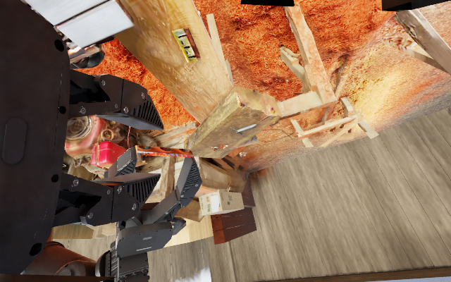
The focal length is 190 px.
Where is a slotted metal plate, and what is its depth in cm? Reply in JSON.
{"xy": [189, 46], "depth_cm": 39.9}
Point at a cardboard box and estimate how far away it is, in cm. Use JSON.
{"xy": [215, 206], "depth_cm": 190.2}
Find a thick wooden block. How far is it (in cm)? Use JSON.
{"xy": [246, 112], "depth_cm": 54.8}
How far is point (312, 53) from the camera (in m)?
0.852
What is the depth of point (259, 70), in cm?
137.7
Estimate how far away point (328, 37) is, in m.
1.123
